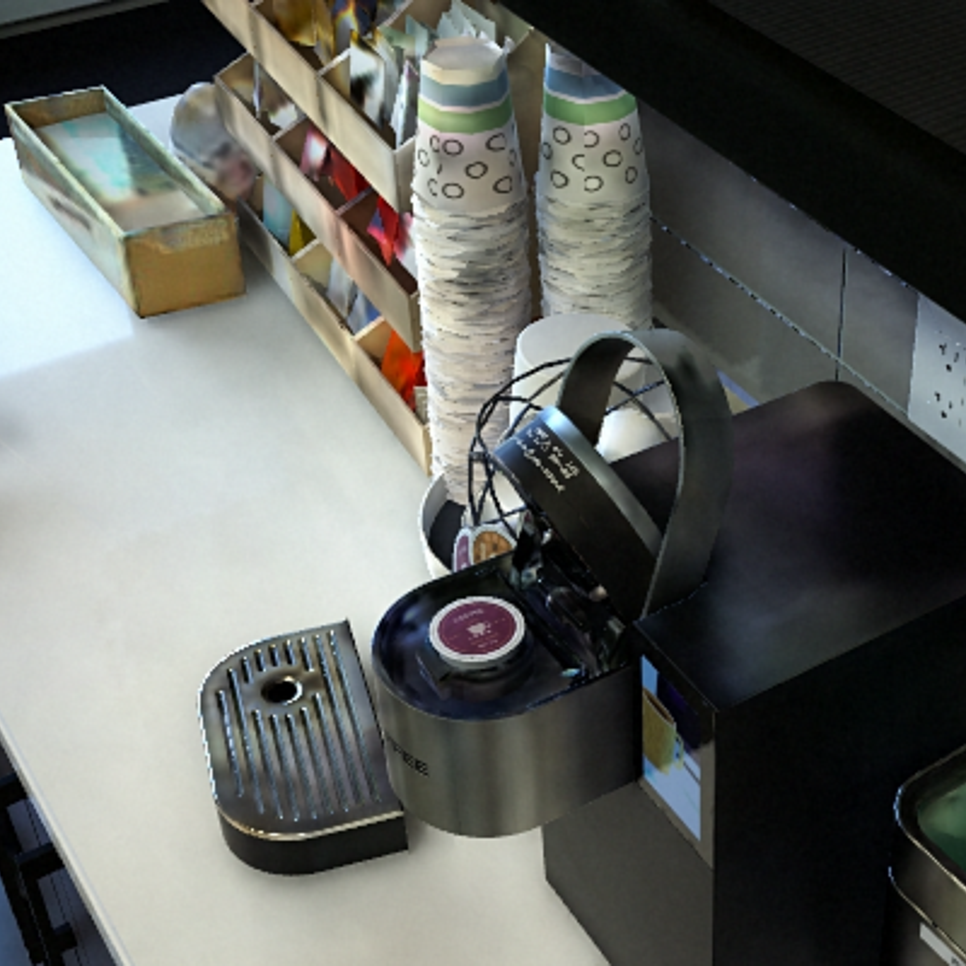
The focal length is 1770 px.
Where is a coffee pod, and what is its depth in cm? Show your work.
Position in the image: (484, 621)
Endpoints: (429, 632), (524, 632)
Apparent size = 524 - 429 = 95 px
Actual size ≈ 5.0 cm
Distance = focal length · actual size / apparent size = 1770 · 5.0 / 95 = 93.2 cm
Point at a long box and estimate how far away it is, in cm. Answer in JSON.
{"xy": [170, 259], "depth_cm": 172.3}
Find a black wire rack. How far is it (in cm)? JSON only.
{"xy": [501, 496], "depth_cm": 122.0}
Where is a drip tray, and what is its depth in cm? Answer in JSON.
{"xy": [286, 730], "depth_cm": 125.0}
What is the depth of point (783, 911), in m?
1.006
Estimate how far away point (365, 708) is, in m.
1.269
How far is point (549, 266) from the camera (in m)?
1.361
